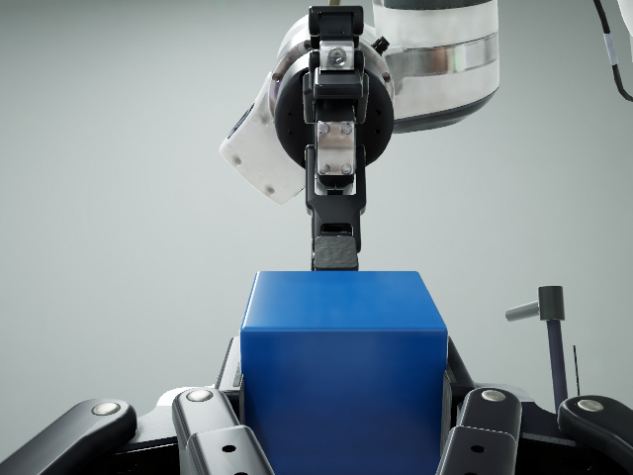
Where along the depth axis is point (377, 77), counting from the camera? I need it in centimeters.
Around 42.8 centimeters.
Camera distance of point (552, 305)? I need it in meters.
Around 1.356 meters.
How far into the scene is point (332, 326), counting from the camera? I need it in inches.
Around 6.5 inches.
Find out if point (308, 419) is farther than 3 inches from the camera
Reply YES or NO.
YES.
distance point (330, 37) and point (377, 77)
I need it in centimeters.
Around 8.8 centimeters.
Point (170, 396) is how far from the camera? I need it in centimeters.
Around 16.2 centimeters.
